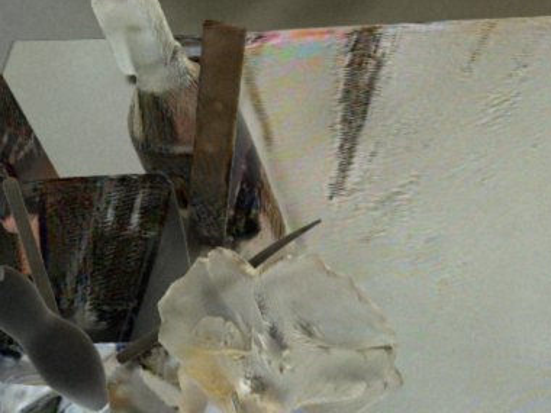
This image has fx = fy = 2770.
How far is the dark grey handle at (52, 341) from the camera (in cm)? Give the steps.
Actual size: about 2.6 cm
Edge pixels: (30, 360), (74, 324)
Size in the image = sqrt((74 - 30)^2 + (360 - 324)^2) = 57 px
Distance = focal length * actual size / size in the image = 2770 * 2.6 / 57 = 126.4 cm
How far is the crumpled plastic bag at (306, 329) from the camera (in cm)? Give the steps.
Actual size: about 10.5 cm
Edge pixels: (159, 329), (392, 329)
Size in the image = 392 - 159 = 233 px
Distance = focal length * actual size / size in the image = 2770 * 10.5 / 233 = 124.8 cm
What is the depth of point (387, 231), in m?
1.570
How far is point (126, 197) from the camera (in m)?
1.433
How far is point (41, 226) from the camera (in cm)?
143.5
